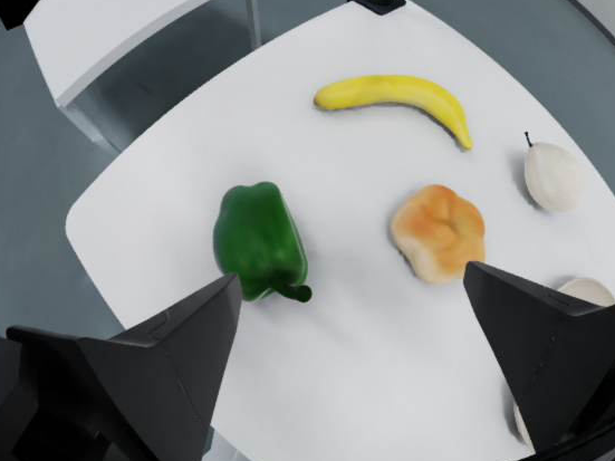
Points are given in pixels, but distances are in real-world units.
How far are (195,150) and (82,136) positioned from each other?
1337 millimetres

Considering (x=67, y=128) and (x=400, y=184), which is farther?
(x=67, y=128)

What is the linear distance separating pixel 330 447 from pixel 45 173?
164.7cm

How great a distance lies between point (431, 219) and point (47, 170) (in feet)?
5.437

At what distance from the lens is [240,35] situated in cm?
130.8

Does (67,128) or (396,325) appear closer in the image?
(396,325)

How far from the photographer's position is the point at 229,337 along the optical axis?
95 mm

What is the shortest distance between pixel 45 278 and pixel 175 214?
1248 mm

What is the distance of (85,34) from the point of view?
1.203 feet

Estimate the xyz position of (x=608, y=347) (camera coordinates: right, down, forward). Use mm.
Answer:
(64, 24, 39)

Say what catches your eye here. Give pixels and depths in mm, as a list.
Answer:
- yellow banana (444, 111): 300 mm
- white pear (548, 170): 250 mm
- orange brown bread roll (455, 223): 251 mm

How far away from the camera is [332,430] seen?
0.239 metres

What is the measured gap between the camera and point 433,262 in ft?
0.799

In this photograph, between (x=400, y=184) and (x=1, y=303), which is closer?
(x=400, y=184)

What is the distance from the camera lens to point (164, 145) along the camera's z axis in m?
0.307

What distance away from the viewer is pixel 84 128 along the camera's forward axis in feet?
1.411

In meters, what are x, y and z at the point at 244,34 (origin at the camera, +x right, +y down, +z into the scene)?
(-0.327, -0.990, 1.310)

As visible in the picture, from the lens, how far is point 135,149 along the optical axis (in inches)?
12.04
